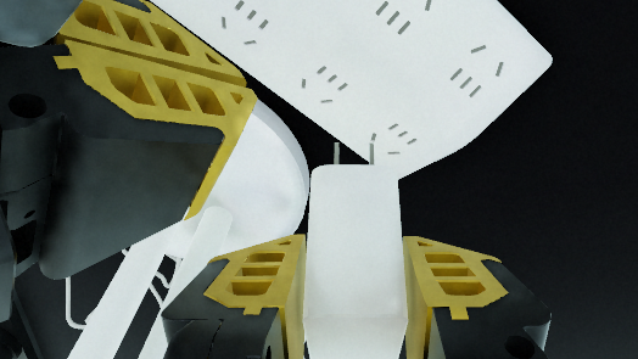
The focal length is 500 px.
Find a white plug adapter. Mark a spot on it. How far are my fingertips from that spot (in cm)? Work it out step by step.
Where the fingertips would meet: pixel (354, 252), depth ≈ 17.4 cm
White plug adapter: pixel (340, 230), depth ≈ 14.9 cm
Forward = object depth - fingertip depth = 14.9 - 17.4 = -2.5 cm
Right of the fingertips ≈ -0.4 cm
Down from the fingertips ≈ -1.2 cm
Total distance = √(forward² + right² + down²) = √((-2.5)² + (-0.4)² + (-1.2)²) = 2.8 cm
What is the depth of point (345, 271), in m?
0.14
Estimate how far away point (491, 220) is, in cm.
32.4
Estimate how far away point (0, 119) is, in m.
0.09
